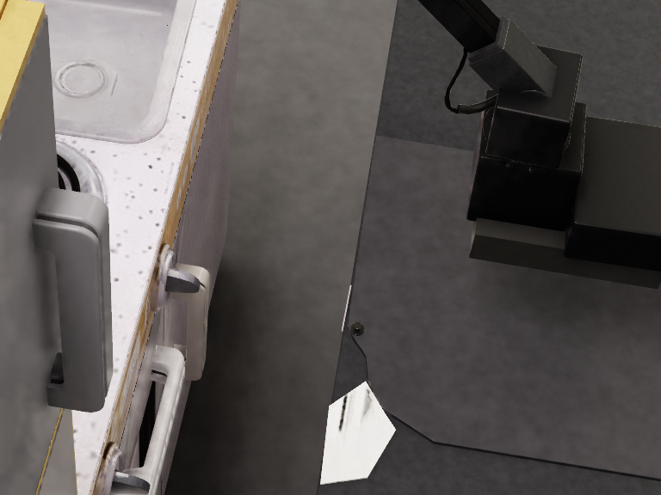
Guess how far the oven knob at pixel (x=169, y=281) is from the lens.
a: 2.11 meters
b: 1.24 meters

b

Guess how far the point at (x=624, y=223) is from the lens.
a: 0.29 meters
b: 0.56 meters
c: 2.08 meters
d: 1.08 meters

d

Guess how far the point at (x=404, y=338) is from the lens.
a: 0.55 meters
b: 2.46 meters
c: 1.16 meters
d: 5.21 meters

c

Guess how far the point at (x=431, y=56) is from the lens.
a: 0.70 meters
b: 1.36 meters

b

